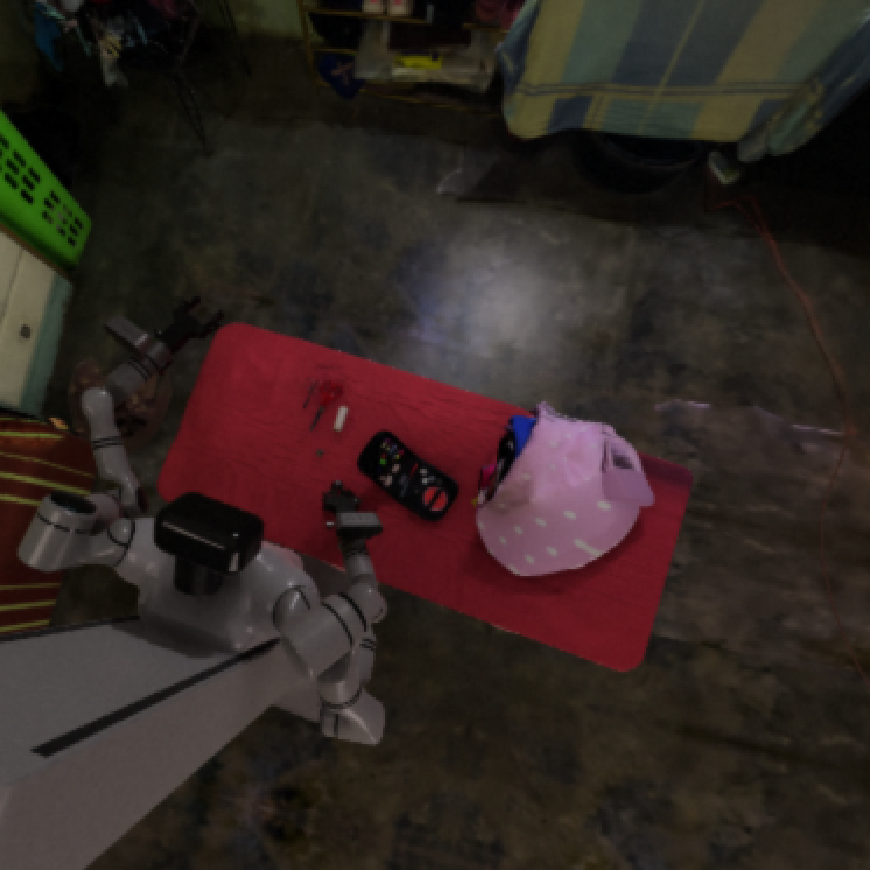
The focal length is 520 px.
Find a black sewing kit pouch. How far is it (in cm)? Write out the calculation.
Pixel: (390, 455)
Edges: (364, 445), (449, 508)
Apparent span = √((449 − 364)² + (508 − 445)²) = 106 px
Real span ≈ 26.1 cm
Depth = focal length × real span ÷ apparent span = 520 × 26.1 ÷ 106 = 128.0 cm
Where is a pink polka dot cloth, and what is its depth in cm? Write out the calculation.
Pixel: (560, 511)
Edges: (530, 575), (608, 426)
Apparent span = √((608 − 530)² + (575 − 426)²) = 168 px
Real span ≈ 37.8 cm
Depth = focal length × real span ÷ apparent span = 520 × 37.8 ÷ 168 = 117.0 cm
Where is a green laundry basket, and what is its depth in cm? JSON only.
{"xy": [38, 206], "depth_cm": 199.9}
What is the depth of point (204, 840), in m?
1.890
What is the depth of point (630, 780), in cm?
185.6
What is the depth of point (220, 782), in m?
1.919
